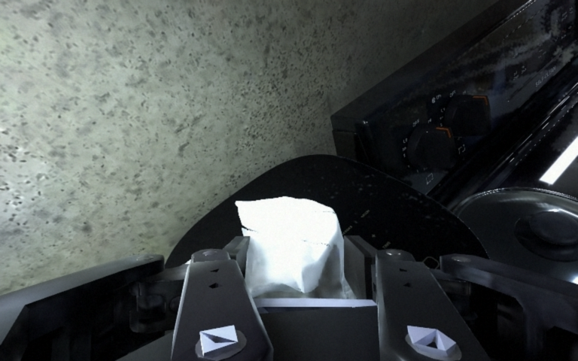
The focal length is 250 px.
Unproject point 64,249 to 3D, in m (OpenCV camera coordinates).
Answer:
(-0.227, 0.070, 0.254)

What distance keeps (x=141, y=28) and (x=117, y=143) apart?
0.346 feet

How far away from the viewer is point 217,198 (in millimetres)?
331

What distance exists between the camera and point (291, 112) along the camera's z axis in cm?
34.0

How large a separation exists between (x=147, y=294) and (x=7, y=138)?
0.753 ft

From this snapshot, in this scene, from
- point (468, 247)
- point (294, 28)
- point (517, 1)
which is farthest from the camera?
point (517, 1)

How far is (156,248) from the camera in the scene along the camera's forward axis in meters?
0.31

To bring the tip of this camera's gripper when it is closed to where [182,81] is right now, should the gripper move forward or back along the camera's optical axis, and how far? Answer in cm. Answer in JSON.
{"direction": "forward", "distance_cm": 11.9}

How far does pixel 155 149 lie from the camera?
0.862 ft

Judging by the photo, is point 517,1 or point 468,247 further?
point 517,1

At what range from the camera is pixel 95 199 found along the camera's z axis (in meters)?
0.25

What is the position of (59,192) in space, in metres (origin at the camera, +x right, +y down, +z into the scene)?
(-0.212, 0.011, 0.232)

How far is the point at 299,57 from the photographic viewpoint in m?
0.31

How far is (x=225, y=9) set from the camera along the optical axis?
0.24 metres

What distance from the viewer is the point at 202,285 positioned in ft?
0.15

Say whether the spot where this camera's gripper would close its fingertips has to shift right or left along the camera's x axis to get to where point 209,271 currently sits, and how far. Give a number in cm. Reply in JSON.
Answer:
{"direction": "left", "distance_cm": 2.2}

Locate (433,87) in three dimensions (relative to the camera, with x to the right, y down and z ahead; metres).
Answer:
(0.171, -0.110, 0.298)

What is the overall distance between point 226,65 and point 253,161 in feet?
0.40

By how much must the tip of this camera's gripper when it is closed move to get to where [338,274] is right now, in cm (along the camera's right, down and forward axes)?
(2.2, 1.3, 0.7)

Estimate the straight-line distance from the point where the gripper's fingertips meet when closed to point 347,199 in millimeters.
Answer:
136

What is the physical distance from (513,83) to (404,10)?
7.87 inches

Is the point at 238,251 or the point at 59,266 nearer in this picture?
the point at 238,251

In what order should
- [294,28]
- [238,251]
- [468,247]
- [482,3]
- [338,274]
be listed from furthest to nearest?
1. [482,3]
2. [294,28]
3. [468,247]
4. [338,274]
5. [238,251]

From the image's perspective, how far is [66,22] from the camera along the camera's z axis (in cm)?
19.0

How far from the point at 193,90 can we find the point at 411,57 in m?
0.37

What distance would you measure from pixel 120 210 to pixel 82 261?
0.07m

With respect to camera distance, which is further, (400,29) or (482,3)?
(482,3)
